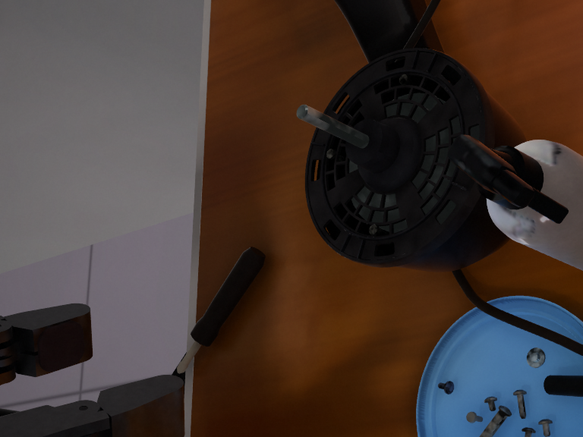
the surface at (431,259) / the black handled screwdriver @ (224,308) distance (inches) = 9.0
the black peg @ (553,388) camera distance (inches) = 23.5
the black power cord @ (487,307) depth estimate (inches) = 25.0
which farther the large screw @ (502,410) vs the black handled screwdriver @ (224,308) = black handled screwdriver
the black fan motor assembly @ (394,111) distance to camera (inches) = 25.1
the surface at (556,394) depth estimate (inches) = 23.6
